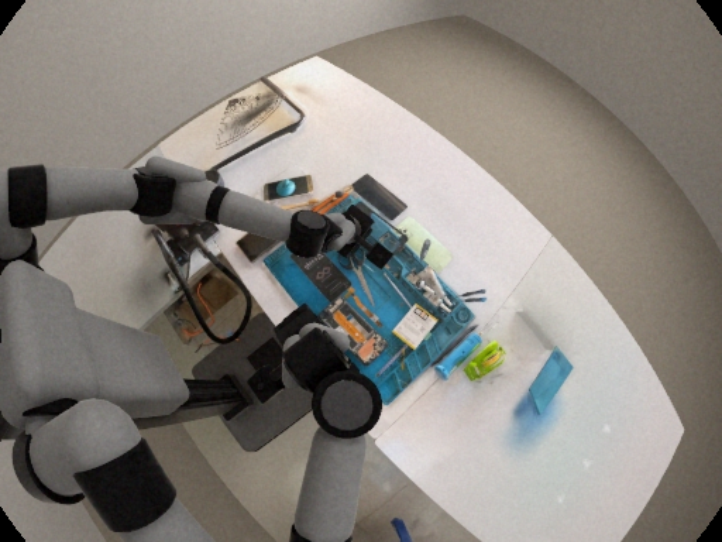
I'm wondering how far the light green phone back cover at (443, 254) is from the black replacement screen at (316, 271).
roughly 322 mm
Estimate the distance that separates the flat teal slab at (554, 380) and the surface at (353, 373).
roughly 646 mm
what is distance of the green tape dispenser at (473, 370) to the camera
roughly 609 mm
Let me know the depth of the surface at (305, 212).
roughly 472 mm
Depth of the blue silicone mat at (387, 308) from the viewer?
roughly 687 mm
